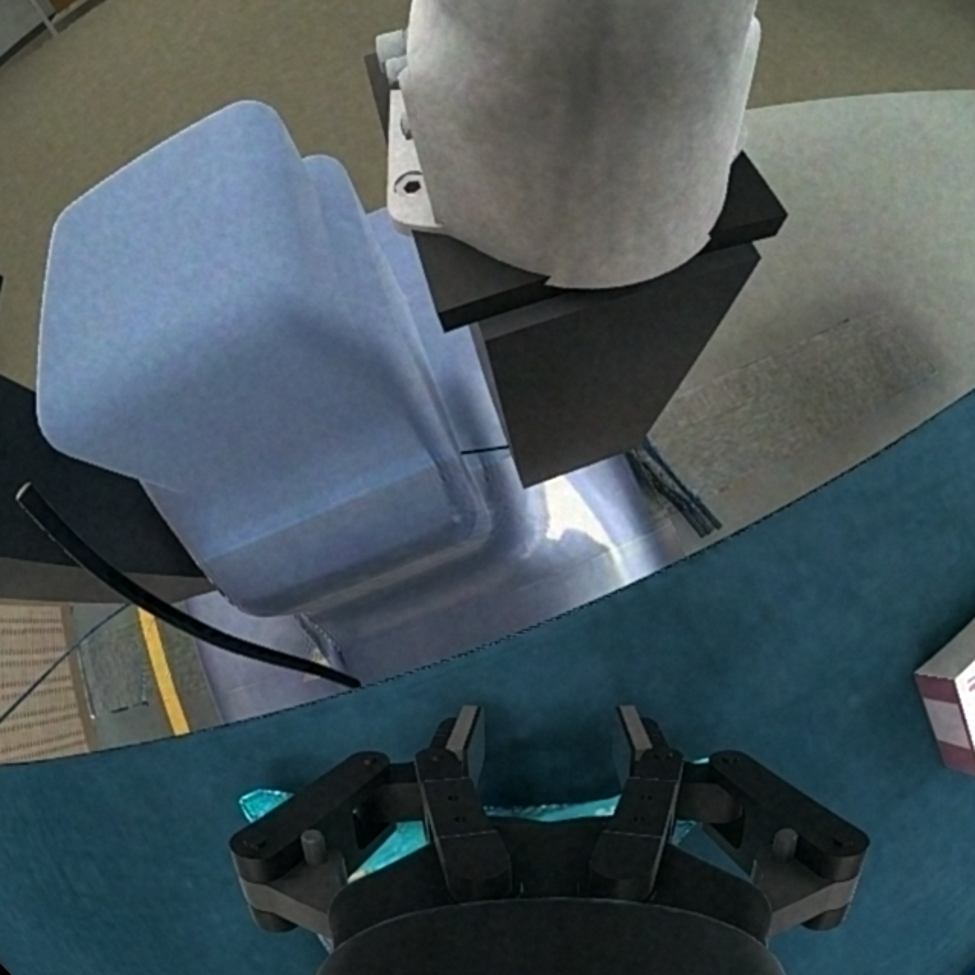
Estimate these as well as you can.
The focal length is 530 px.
- How much lateral travel brings the tool tip in line with the surface at (x=468, y=230)? In centimetres, please.
- The arm's lateral step to align the jaws with the surface at (x=468, y=230) is 3.3 cm left.
- Tell me whether the jaws would still fall short of the surface at (x=468, y=230) once pushed 5.3 cm along their axis. Write 1 for yes and 0 for no.
- 0
- How far to go forward till I'm level with the surface at (x=55, y=474)? In centimetres, please.
- Along the tool axis, the surface at (x=55, y=474) sits beyond the tool tip by 11.9 cm.
- Across and up/down, how far is the surface at (x=590, y=389) from where the TCP is pointing? In centimetres, please.
- Depth aside, aligning with the surface at (x=590, y=389) needs a move of 2.7 cm right and 15.0 cm up.
- What's the planar correction from the current tool axis to the surface at (x=55, y=474)? In centimetres, please.
- To point right at the surface at (x=55, y=474), I need to shift 39.1 cm left and 8.3 cm up.
- Along the approach axis only, how far from the fingertips to the surface at (x=590, y=389)? In centimetres, please.
- Along where the gripper points, the separation between its tips and the surface at (x=590, y=389) is 15.7 cm.
